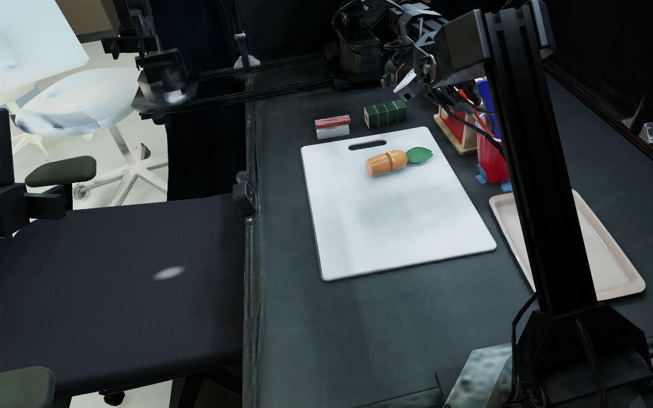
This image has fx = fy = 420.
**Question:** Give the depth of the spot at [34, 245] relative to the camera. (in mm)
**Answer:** 1046 millimeters.

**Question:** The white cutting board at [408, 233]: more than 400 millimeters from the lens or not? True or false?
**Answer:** True.

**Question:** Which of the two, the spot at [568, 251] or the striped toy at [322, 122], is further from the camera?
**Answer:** The striped toy at [322, 122].

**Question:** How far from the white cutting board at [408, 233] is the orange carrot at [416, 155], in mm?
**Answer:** 187 millimeters.

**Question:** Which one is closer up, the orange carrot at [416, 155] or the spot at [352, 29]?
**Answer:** The orange carrot at [416, 155].

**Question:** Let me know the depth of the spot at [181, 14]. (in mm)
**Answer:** 1174 millimeters.

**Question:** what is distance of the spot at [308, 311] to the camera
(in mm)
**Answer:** 619 millimeters.

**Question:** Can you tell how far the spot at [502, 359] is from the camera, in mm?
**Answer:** 498 millimeters.

